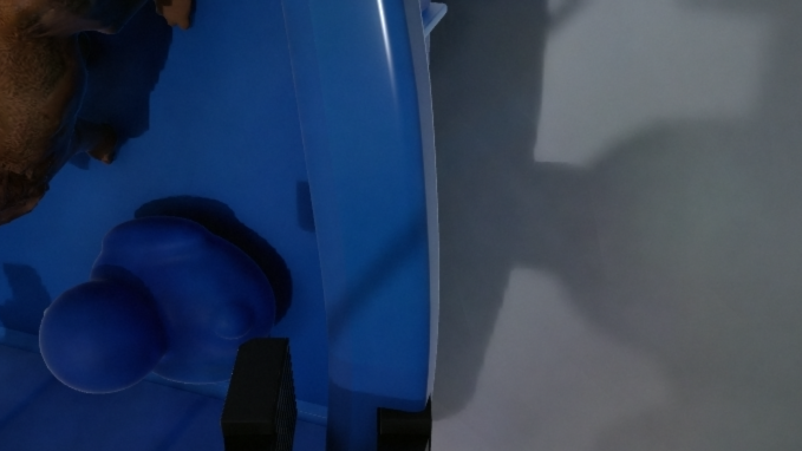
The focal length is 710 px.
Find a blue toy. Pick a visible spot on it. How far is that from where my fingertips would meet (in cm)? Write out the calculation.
Where the fingertips would meet: pixel (335, 383), depth: about 12.1 cm
Blue toy: pixel (170, 283), depth: about 17.0 cm
Ahead = object depth - fingertip depth = 17.0 - 12.1 = 4.9 cm
Right of the fingertips: about -4.3 cm
Down from the fingertips: about -1.5 cm
Distance = sqrt(ahead^2 + right^2 + down^2) = sqrt(4.9^2 + (-4.3)^2 + (-1.5)^2) = 6.7 cm
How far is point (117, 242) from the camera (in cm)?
17.4
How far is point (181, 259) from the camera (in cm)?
17.1
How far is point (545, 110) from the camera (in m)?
0.161
